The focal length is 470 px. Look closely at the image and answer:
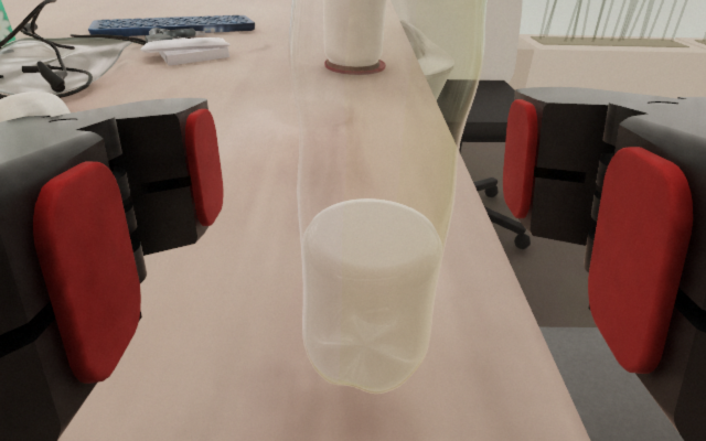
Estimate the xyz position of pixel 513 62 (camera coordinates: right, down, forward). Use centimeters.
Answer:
(55.4, -54.6, 161.0)

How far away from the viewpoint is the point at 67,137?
0.083 m

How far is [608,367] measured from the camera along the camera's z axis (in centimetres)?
65.9

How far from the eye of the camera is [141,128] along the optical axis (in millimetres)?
121

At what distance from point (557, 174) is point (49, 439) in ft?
0.420

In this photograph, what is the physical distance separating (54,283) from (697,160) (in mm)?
89

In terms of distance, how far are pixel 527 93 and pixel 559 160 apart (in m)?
0.032

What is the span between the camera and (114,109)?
0.451 feet

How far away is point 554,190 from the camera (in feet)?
0.421

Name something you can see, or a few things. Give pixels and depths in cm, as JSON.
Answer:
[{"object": "flat white packet", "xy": [200, 44], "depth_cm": 67.3}, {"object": "clear bottle", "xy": [372, 184], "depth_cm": 14.8}]

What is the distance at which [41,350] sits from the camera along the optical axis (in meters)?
0.064

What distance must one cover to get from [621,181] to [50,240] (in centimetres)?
8.8

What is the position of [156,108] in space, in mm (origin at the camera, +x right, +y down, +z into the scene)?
(-58, -33, 137)

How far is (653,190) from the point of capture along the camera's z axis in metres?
0.067

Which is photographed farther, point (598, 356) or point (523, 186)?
point (598, 356)

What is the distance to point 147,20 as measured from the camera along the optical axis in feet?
2.772

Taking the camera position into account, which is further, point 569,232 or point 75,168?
point 569,232

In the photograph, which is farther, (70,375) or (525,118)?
(525,118)
